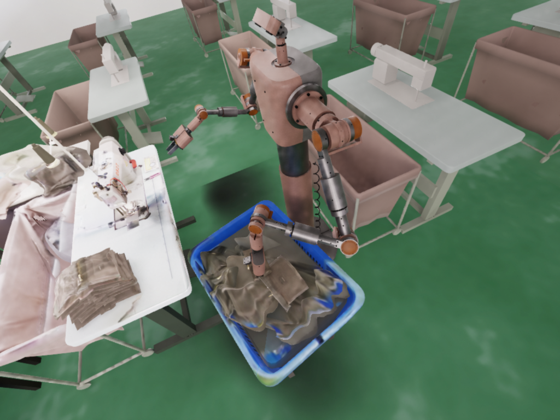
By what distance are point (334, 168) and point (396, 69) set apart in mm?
936

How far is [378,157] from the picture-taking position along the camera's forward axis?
177.5cm

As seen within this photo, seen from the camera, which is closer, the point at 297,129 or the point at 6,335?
the point at 297,129

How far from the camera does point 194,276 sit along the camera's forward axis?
1960mm

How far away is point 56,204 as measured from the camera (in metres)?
1.759

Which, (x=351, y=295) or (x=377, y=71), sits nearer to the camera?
(x=351, y=295)

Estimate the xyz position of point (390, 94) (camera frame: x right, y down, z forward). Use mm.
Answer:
(767, -797, 1818)

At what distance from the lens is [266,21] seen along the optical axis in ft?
2.797

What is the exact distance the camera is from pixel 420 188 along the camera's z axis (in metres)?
1.862

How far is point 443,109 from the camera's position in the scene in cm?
164.6

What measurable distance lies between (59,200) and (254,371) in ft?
5.688

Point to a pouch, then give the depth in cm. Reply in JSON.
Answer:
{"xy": [71, 276], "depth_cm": 104.0}

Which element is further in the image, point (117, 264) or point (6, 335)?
point (6, 335)

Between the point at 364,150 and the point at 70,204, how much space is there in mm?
2072

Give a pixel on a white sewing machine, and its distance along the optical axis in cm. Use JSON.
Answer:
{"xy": [123, 179], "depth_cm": 157.5}

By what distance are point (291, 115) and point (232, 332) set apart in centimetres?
84.8

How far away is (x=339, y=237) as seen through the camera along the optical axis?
936 mm

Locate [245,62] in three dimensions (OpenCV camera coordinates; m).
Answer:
(-0.167, -0.724, 1.285)

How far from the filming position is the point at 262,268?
963 mm
